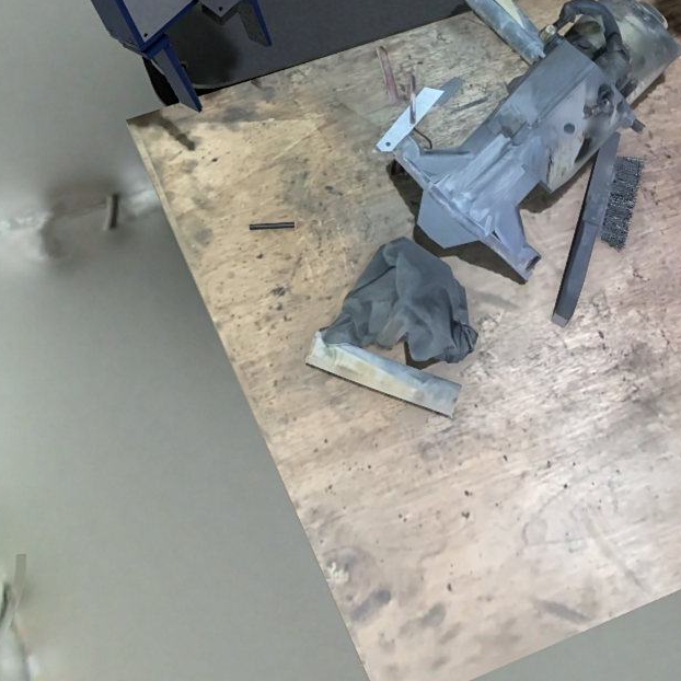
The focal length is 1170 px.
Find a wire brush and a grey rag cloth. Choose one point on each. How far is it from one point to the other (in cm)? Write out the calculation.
Wire brush: pixel (609, 184), depth ~ 121.9 cm
Grey rag cloth: pixel (427, 312), depth ~ 111.4 cm
Offset in the image plane ~ 23.2 cm
Depth offset = 121.9 - 111.4 = 10.5 cm
Straight-line distance = sqrt(offset in the image plane**2 + depth offset**2) = sqrt(23.2**2 + 10.5**2) = 25.5 cm
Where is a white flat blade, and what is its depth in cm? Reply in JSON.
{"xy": [399, 127], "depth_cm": 122.5}
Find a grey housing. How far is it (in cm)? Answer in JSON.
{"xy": [481, 171], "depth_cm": 108.8}
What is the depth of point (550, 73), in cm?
107.7
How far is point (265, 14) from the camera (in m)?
1.40
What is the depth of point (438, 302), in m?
1.12
